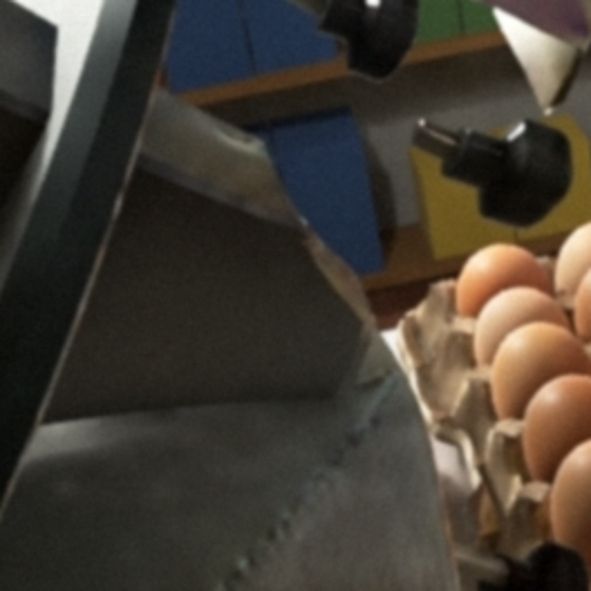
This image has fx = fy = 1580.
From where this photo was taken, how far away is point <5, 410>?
26.9 centimeters
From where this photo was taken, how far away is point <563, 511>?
56.7 centimeters
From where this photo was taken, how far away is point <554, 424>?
60.2 centimeters
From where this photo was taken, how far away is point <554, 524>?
57.5 centimeters
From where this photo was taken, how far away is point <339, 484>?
34.5 centimeters
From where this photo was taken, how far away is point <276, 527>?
34.0 centimeters
